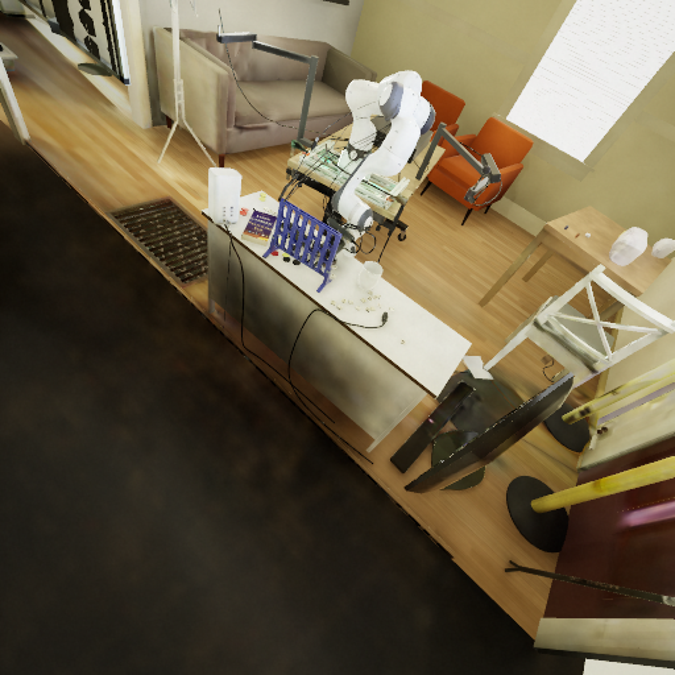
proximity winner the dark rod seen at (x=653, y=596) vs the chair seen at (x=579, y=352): dark rod
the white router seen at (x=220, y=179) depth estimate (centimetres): 127
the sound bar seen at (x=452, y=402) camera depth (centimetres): 196
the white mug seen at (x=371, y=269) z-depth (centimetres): 142
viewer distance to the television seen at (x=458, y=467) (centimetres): 127
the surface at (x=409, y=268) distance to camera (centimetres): 272
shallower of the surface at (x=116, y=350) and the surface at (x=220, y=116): surface at (x=116, y=350)
